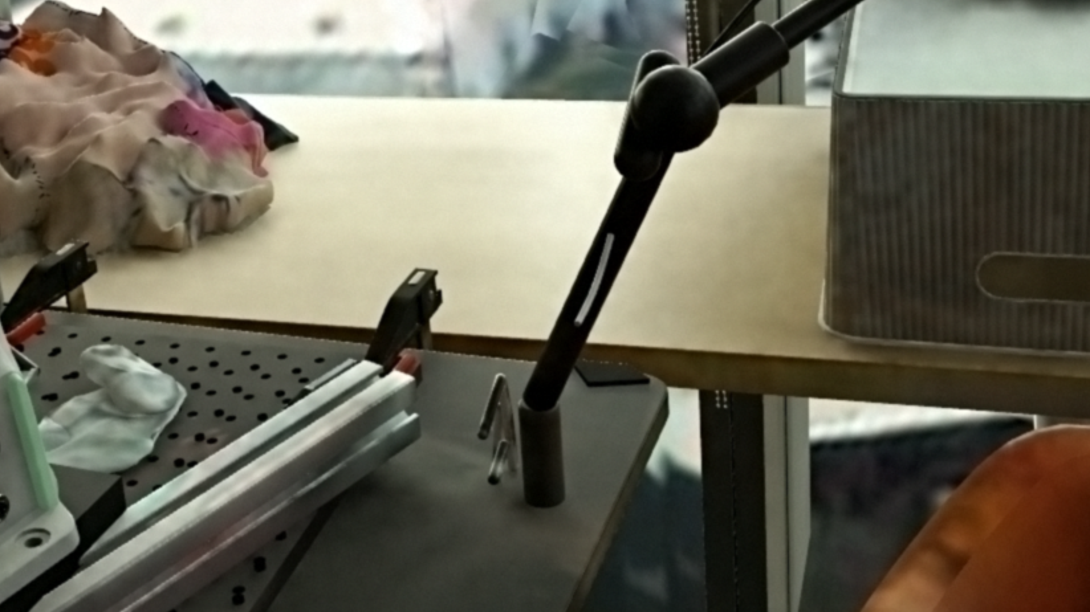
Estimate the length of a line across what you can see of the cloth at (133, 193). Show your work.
True size ≈ 17.6 cm
Endpoints: (46, 199), (273, 186)
Size in pixels = √((273 − 46)² + (199 − 186)²) = 227 px
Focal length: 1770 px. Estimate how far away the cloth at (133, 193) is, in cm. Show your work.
Depth = focal length × true size / size in pixels = 1770 × 17.6 / 227 = 137.2 cm
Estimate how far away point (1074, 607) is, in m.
0.90
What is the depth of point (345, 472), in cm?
94.8
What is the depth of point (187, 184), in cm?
136.4
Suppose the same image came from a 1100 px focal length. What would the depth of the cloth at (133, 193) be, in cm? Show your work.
Depth = focal length × true size / size in pixels = 1100 × 17.6 / 227 = 85.3 cm
